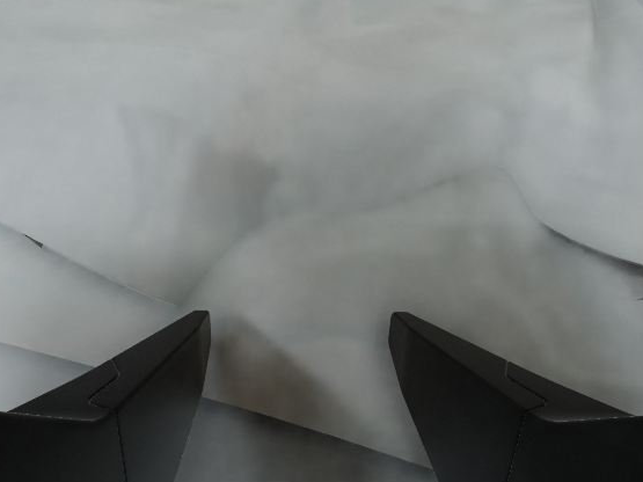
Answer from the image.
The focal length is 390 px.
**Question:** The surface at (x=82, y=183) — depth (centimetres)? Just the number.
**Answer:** 11.6

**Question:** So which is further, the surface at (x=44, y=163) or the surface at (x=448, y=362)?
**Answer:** surface at (x=44, y=163)

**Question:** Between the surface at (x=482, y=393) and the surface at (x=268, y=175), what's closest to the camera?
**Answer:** surface at (x=482, y=393)

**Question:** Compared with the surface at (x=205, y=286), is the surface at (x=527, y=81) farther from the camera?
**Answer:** yes

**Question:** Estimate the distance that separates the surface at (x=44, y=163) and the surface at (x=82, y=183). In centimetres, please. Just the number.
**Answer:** 1.5

